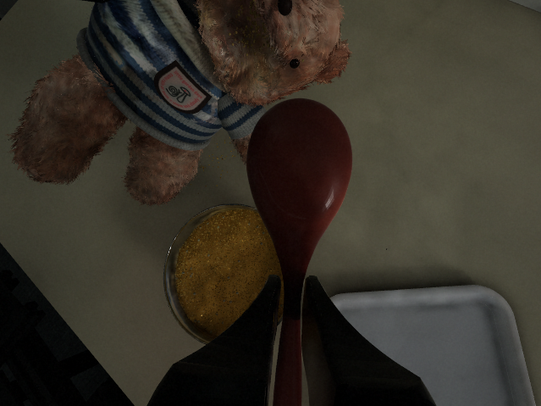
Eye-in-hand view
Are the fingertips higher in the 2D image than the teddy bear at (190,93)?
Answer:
No.
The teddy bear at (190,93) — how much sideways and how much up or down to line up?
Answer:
0.079 meters to the left and 0.103 meters up.
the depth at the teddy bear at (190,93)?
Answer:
Close to 0.187 meters.
